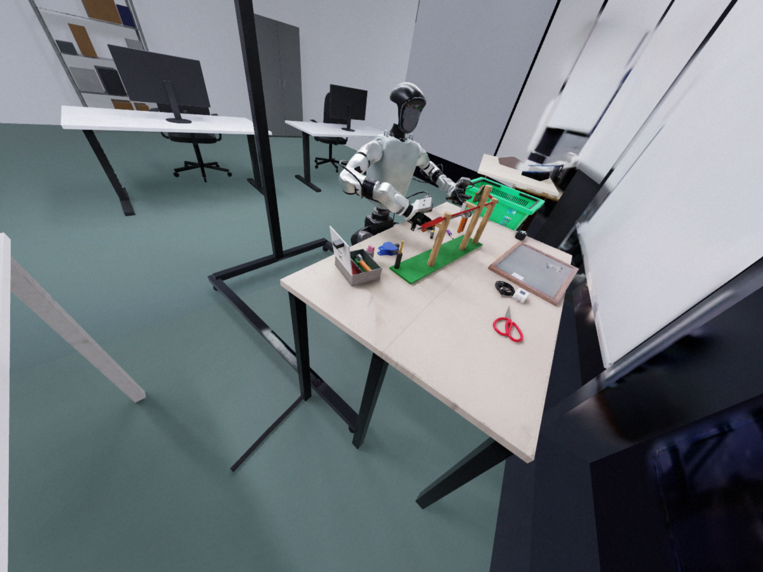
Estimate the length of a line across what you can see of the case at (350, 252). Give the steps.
Real span ≈ 14.1 cm
Edges: (335, 257), (374, 246)
Span in pixels = √((374 - 335)² + (257 - 246)²) = 41 px
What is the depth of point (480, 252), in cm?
108.4
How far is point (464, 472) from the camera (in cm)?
67.5
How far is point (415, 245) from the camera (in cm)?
103.8
